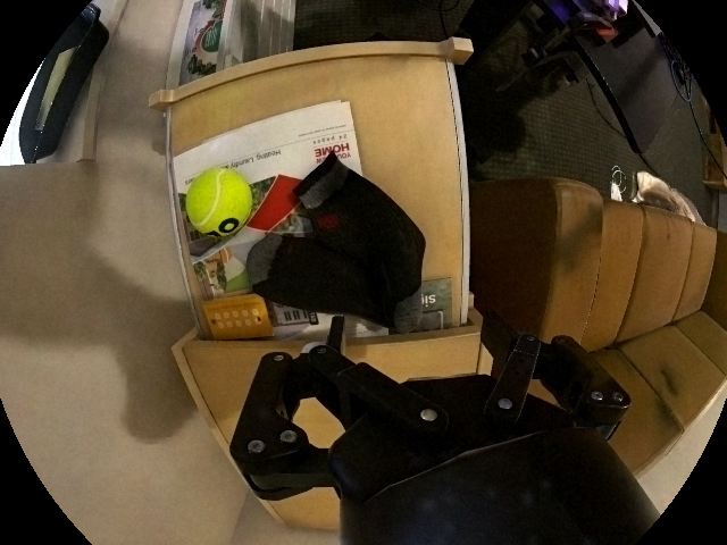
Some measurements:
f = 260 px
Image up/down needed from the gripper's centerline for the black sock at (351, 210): up
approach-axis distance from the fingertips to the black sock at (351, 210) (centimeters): 9.1
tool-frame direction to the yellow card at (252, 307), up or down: down
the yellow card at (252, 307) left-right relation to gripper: left
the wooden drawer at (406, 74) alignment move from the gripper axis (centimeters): right by 1.1 and up by 21.6
